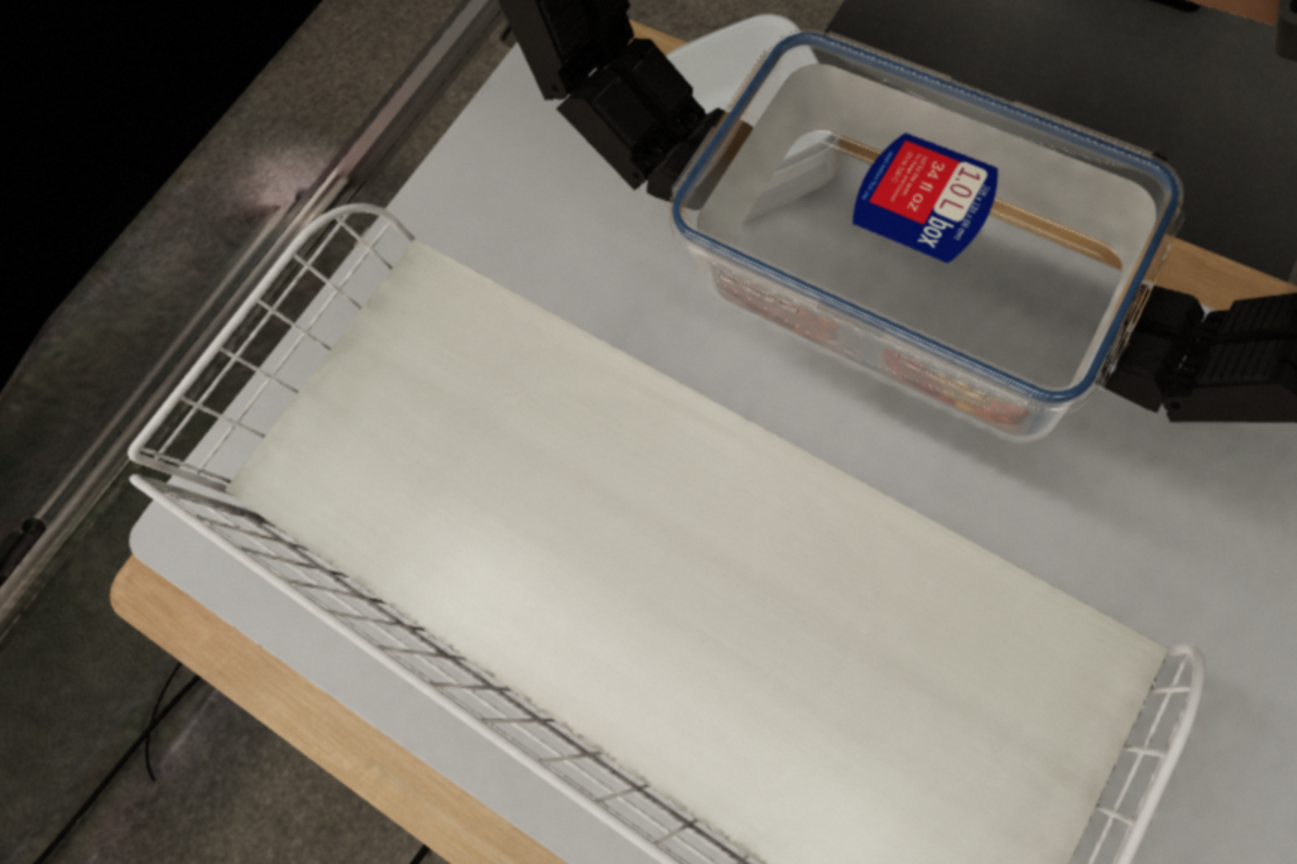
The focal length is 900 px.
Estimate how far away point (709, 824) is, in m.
0.34
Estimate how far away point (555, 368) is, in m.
0.41
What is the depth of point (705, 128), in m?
0.44
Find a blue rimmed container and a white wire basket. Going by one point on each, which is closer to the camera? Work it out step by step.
Blue rimmed container: at (996, 275), depth ≈ 35.7 cm
White wire basket: at (525, 509), depth ≈ 39.4 cm
Compare the depths: 35.7 < 39.4
Answer: blue rimmed container
